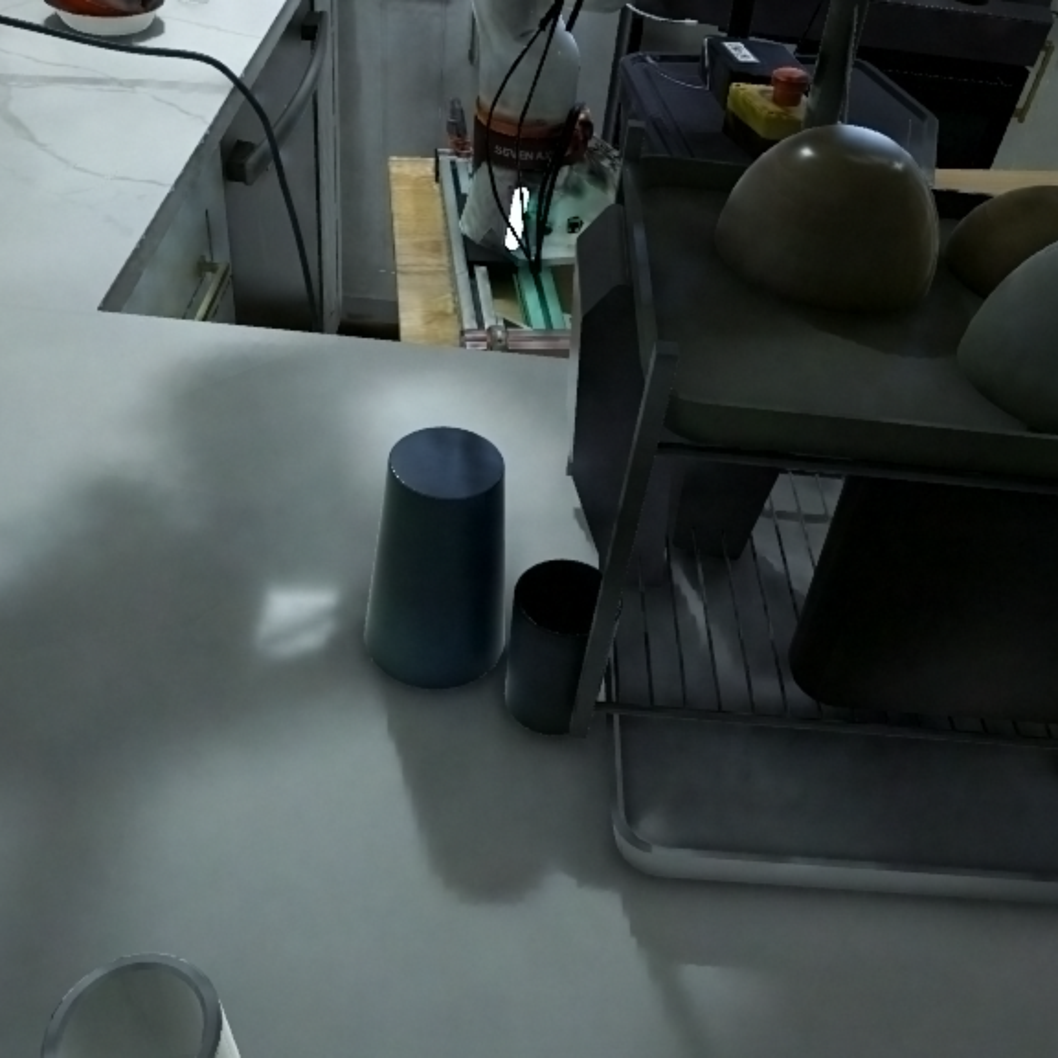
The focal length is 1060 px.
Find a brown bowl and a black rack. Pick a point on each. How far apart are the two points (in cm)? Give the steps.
Brown bowl: pixel (862, 186), depth ≈ 48.1 cm
Black rack: pixel (676, 518), depth ≈ 66.0 cm
Offset in the image plane ≈ 16.2 cm
Depth offset = 66.0 − 48.1 = 17.9 cm
Straight-line distance = √(offset in the image plane² + depth offset²) = √(16.2² + 17.9²) = 24.1 cm
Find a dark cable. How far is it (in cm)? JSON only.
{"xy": [89, 39], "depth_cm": 113.0}
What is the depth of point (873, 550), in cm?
49.1
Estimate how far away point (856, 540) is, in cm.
49.7
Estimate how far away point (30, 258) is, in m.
0.88
